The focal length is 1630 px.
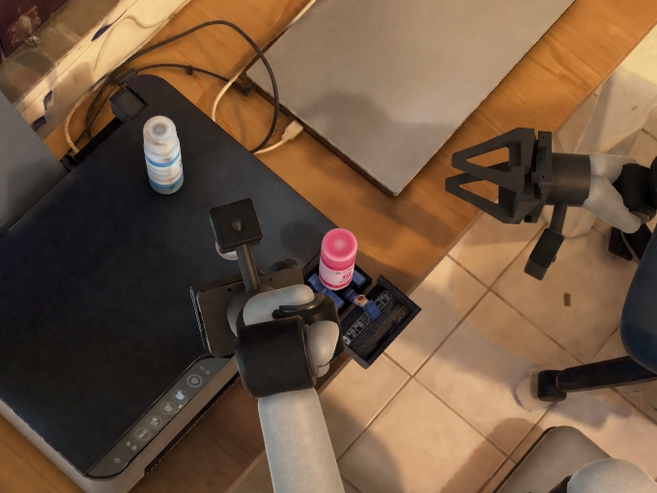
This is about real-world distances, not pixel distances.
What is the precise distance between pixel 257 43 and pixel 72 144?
0.891 ft

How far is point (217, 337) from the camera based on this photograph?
1540 mm

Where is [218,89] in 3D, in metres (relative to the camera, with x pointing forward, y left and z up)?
(2.013, 0.136, 0.194)

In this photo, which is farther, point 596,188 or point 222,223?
point 596,188

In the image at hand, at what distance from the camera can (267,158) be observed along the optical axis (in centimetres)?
198.4

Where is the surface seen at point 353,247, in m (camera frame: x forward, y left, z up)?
(1.696, -0.026, -0.002)

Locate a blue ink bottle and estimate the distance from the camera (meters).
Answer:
[170, 172], 1.714 meters

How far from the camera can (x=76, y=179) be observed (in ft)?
5.812

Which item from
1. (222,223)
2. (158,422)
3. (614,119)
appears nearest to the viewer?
(222,223)

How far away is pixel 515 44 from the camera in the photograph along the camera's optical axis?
2.027 metres

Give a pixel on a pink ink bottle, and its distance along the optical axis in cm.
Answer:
(340,249), 169.7 cm

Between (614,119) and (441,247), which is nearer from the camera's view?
(441,247)

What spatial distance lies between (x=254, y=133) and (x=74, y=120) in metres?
0.220

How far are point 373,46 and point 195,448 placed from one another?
1.786 feet

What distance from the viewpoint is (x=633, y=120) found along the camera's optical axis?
8.348ft

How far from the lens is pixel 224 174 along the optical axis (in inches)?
70.10

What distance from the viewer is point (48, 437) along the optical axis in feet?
5.489

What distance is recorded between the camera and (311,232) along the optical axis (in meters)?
1.762

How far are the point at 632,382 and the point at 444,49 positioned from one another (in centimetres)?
89.0
